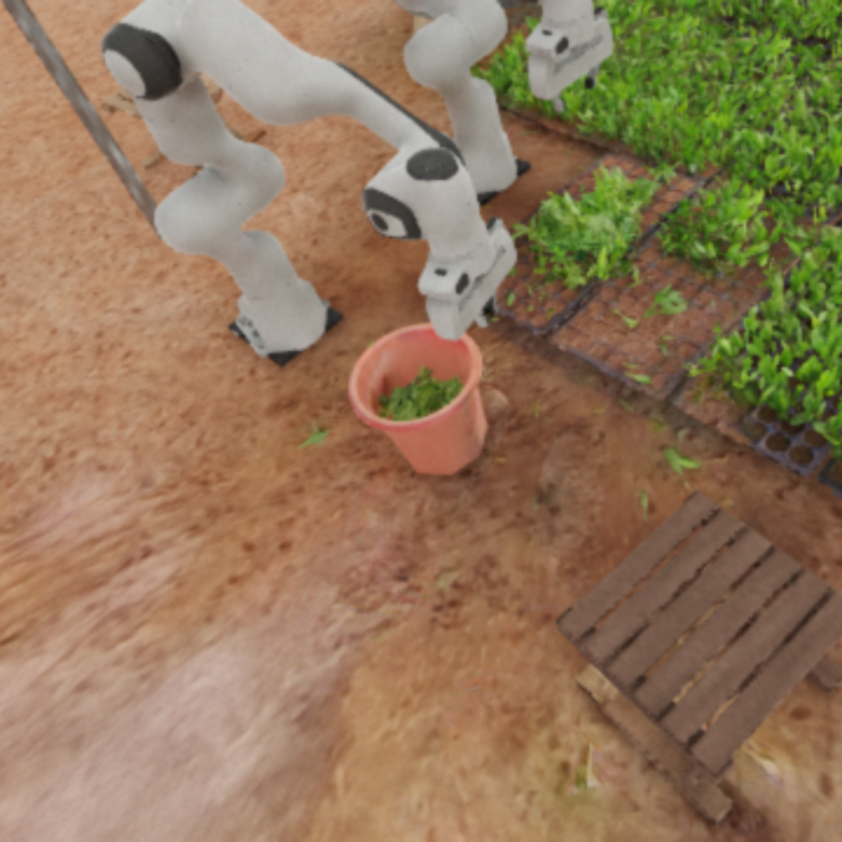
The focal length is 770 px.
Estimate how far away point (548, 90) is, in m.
1.39
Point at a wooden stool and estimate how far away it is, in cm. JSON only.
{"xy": [660, 723], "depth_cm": 83.6}
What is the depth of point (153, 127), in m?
1.22
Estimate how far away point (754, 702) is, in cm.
82.6
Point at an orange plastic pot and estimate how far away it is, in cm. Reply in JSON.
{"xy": [440, 450], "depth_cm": 128.2}
